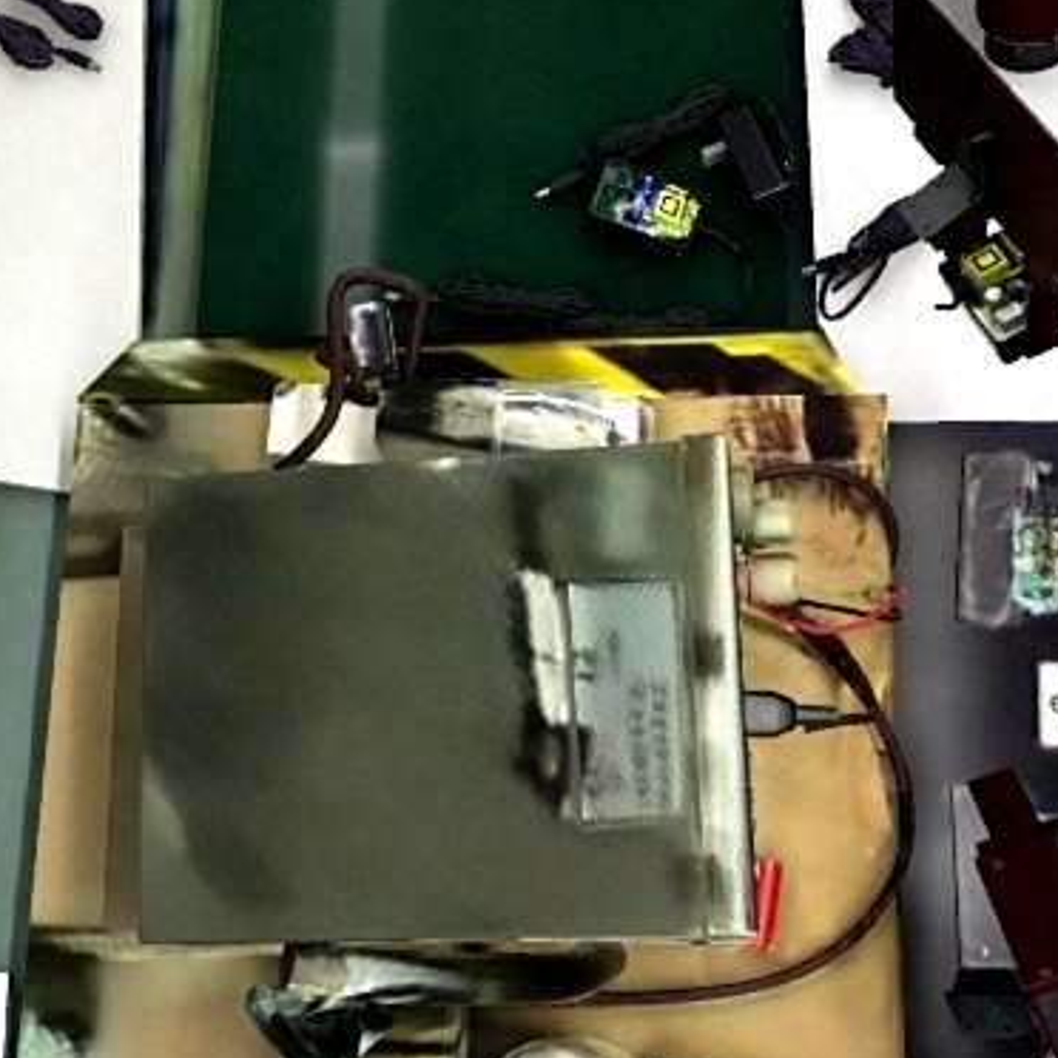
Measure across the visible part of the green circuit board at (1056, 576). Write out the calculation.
True span ≈ 5.4 cm
Edge pixels: (1056, 517), (1056, 611)
Span in pixels = 611 − 517 = 94 px
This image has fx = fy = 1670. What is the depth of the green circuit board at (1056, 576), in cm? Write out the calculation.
Distance from the camera = focal length × true span / span in pixels = 1670 × 5.4 / 94 = 95.9 cm
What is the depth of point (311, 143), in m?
1.18
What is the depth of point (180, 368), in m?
1.10
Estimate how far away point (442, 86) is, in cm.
116.6
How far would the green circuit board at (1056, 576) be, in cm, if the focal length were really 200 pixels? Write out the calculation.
Distance from the camera = focal length × true span / span in pixels = 200 × 5.4 / 94 = 11.5 cm
